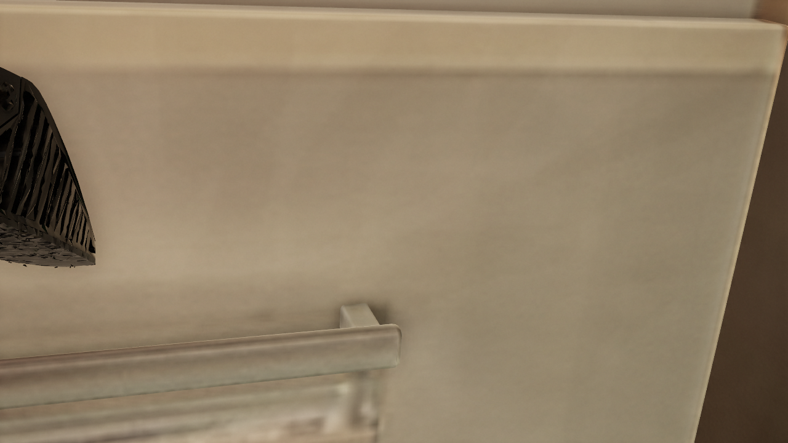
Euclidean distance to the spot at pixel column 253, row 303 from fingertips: 56 millimeters.
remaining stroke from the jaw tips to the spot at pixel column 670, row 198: 87 millimeters.
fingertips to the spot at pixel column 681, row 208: 182 millimeters.
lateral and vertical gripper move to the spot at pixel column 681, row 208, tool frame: Right by 152 millimeters; up by 44 millimeters.
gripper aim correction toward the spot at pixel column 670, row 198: Right by 148 millimeters; up by 46 millimeters.
